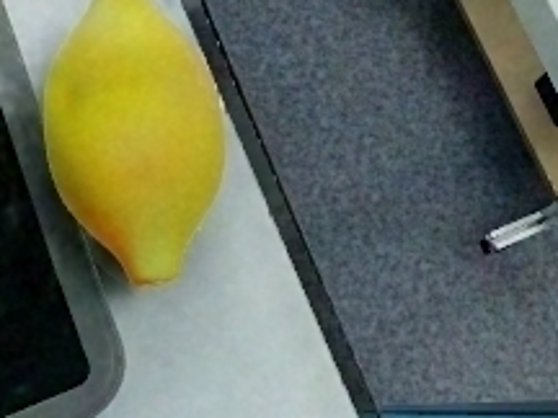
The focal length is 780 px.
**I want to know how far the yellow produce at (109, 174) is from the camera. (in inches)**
6.5

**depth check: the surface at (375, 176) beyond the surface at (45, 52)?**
yes

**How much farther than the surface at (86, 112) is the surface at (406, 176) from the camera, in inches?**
28.7

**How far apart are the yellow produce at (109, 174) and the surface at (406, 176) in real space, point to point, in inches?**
29.7

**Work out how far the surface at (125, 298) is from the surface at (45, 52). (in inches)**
2.6

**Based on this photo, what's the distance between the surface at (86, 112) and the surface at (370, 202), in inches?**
28.8

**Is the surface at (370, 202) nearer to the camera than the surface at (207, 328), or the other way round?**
surface at (207, 328)

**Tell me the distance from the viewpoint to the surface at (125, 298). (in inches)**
7.7

